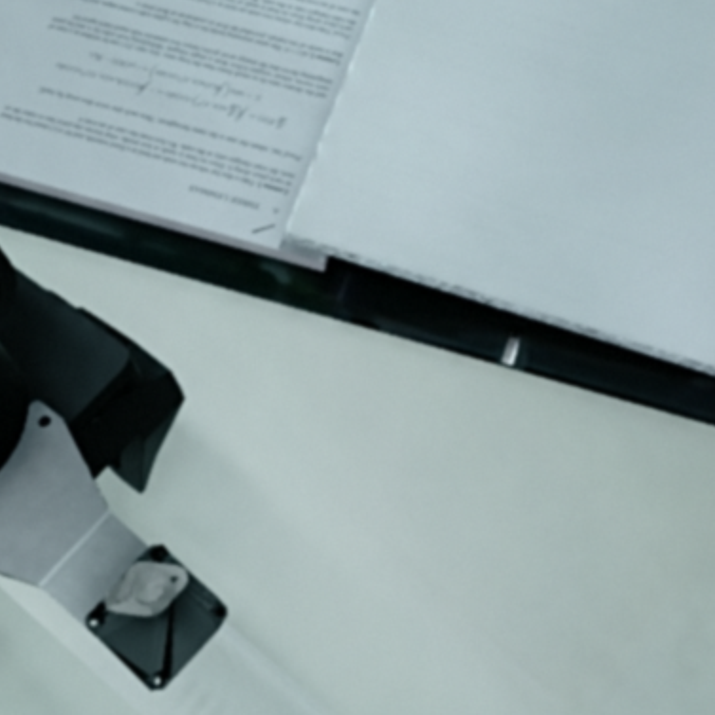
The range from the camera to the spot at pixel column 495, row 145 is 47.4 cm.
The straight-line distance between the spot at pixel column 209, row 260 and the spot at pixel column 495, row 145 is 12.9 cm.
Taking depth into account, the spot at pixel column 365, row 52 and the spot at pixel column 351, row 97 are 2.5 cm apart.
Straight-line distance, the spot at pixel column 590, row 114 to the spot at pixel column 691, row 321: 10.1 cm.
